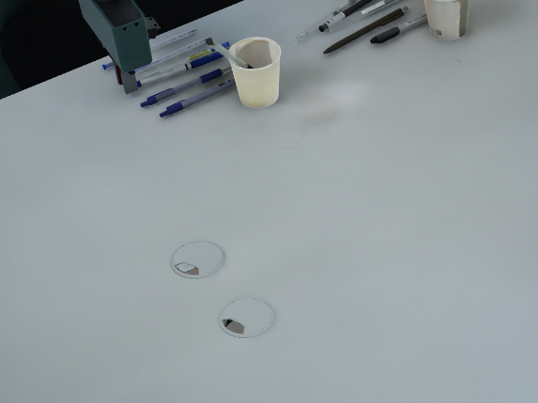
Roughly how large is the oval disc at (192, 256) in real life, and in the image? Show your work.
True span ≈ 5.9 cm
Endpoints: (174, 255), (221, 260)
Span in the image = √((221 − 174)² + (260 − 255)²) = 47 px
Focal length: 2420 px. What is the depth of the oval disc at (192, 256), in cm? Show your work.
Distance = focal length × true span ÷ span in the image = 2420 × 5.9 ÷ 47 = 303.8 cm
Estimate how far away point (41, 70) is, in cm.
371.7
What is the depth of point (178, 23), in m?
3.772
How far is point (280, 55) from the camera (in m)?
3.116
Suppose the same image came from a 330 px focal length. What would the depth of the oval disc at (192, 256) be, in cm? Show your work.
Distance = focal length × true span ÷ span in the image = 330 × 5.9 ÷ 47 = 41.4 cm
